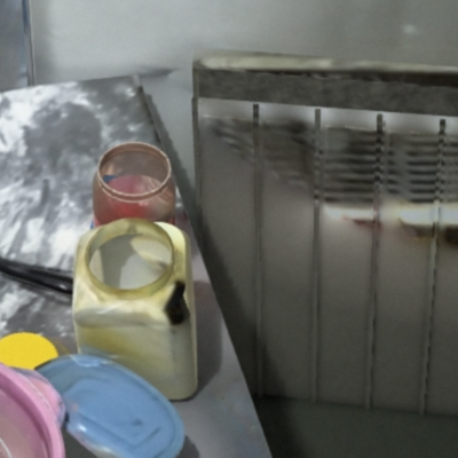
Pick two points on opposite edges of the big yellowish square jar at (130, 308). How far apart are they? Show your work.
Actual size ≈ 15.1 cm
Opposite edges: (72, 308), (194, 308)
Apparent size = 194 − 72 = 122 px
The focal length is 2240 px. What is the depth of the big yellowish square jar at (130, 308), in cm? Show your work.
Depth = focal length × actual size ÷ apparent size = 2240 × 15.1 ÷ 122 = 277.2 cm
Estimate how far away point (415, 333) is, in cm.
362.9
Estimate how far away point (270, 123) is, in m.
3.343
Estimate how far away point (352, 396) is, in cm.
376.5
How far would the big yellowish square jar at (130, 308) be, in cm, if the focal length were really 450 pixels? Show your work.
Depth = focal length × actual size ÷ apparent size = 450 × 15.1 ÷ 122 = 55.7 cm
